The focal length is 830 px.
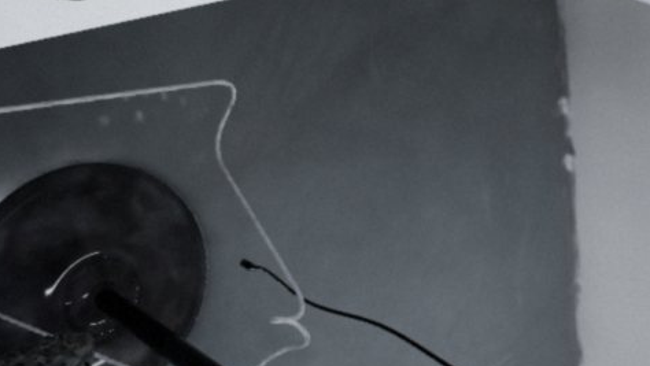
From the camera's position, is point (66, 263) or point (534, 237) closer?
point (66, 263)

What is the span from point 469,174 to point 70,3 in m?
1.542

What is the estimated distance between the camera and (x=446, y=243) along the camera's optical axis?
5.858ft

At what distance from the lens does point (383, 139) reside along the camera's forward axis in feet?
5.322

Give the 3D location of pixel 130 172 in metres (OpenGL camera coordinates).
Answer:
(-0.303, 0.017, -1.308)

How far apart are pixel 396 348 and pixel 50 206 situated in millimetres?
826

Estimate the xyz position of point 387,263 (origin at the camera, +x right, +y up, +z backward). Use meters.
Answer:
(0.128, -0.166, -1.691)

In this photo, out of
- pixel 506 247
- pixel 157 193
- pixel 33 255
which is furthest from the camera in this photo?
pixel 506 247

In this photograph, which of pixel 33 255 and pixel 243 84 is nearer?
pixel 33 255

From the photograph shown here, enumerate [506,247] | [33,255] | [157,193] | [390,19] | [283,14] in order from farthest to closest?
[506,247] → [390,19] → [283,14] → [157,193] → [33,255]

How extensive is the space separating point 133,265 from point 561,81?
1.112 meters

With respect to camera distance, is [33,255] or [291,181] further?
[291,181]

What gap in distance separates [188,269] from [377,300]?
46.4 cm

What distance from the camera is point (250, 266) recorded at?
134.5 cm

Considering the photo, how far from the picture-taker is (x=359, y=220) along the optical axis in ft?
5.331

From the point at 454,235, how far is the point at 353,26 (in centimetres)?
53.7

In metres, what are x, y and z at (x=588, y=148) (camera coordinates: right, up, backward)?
(0.621, 0.081, -1.918)

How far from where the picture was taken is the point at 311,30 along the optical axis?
1.474 meters

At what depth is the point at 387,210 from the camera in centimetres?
166.4

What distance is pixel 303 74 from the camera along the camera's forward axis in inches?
58.33

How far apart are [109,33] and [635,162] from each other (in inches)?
46.54

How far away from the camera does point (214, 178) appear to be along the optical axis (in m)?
1.413

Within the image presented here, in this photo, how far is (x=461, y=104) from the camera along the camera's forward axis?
1.735 meters
